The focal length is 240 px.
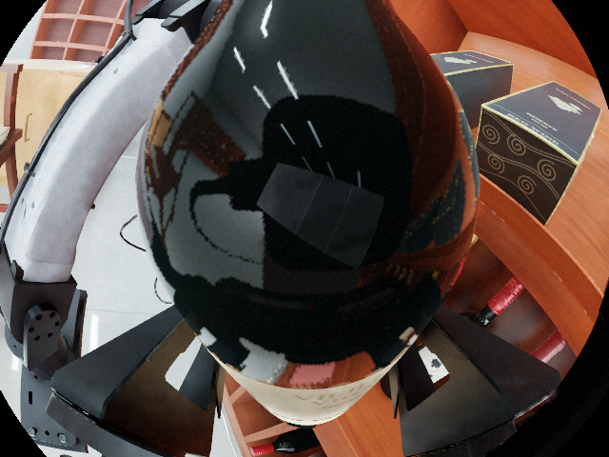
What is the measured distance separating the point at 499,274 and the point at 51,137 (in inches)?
21.27

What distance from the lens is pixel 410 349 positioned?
0.080 metres

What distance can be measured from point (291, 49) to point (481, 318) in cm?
38.3

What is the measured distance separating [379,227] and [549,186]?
202 mm

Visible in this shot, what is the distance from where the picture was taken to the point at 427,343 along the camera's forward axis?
0.058m

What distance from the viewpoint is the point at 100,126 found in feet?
0.320

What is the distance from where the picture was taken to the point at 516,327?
0.248m

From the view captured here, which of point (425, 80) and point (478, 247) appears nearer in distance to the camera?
point (425, 80)

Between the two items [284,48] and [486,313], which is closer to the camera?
[284,48]

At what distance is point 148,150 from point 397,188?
2.8cm

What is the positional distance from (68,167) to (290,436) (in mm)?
675

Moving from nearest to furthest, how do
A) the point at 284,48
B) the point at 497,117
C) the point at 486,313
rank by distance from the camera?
the point at 284,48 < the point at 497,117 < the point at 486,313

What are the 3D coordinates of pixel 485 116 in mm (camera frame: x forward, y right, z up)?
(141, 150, 92)

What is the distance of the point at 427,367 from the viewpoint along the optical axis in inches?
11.41

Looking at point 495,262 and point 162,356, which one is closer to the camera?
point 162,356

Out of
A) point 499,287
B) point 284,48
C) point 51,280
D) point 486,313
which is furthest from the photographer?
point 499,287

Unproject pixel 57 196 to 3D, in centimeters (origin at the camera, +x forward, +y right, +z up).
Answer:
(8.9, -15.4, 2.0)

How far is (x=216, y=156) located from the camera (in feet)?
0.061

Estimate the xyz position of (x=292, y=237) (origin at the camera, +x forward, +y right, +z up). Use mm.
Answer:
(19, -1, -1)

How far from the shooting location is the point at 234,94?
0.018 metres

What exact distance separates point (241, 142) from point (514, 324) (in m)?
0.445

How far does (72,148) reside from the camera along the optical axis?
0.086m

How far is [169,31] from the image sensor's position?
93 mm
